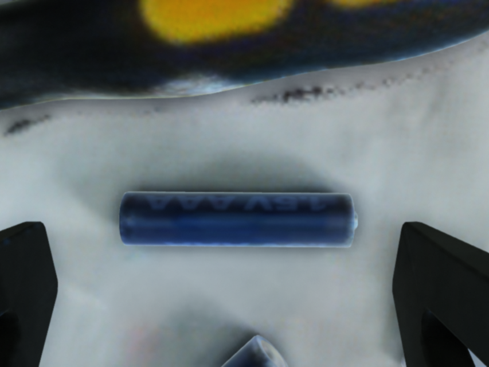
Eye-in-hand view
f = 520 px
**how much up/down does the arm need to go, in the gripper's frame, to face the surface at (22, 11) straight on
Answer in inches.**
up 1.4

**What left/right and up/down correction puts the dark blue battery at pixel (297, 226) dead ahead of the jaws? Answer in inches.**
right 0.5 and up 0.0

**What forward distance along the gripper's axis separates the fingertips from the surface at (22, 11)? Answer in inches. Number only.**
0.7

